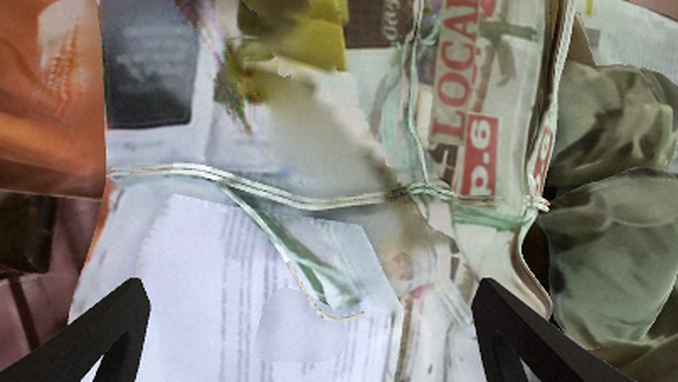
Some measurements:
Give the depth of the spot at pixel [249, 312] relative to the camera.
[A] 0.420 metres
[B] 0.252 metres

[B]

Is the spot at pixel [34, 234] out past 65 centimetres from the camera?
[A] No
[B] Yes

[B]

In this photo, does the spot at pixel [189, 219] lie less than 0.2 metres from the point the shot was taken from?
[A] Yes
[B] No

[B]

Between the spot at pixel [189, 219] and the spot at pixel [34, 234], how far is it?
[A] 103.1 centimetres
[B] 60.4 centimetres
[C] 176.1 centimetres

[A]

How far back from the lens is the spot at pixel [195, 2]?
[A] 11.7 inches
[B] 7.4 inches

[A]

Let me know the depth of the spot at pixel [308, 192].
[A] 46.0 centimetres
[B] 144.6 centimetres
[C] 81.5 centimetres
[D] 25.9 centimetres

[D]

